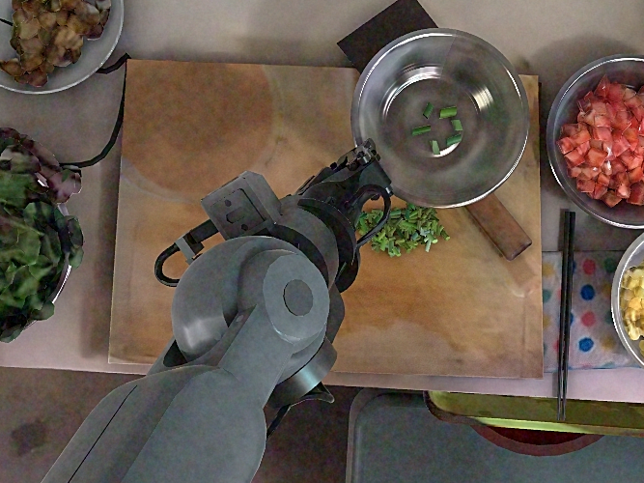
Q: Depth check: which is nearer the camera, pixel (x=93, y=305) or pixel (x=420, y=199)?
A: pixel (x=420, y=199)
Q: Order the steel bowl at pixel (x=381, y=87) and pixel (x=295, y=347) by distance to the camera: which is closest?
A: pixel (x=295, y=347)
Q: Let me know the depth of pixel (x=122, y=468).
A: 42.5 cm
Q: Determine whether pixel (x=9, y=129) is positioned at a distance of less than 50 cm from the camera. Return a boolean.
A: false
Q: How far from the camera would you say pixel (x=336, y=129) is?
A: 88.9 cm
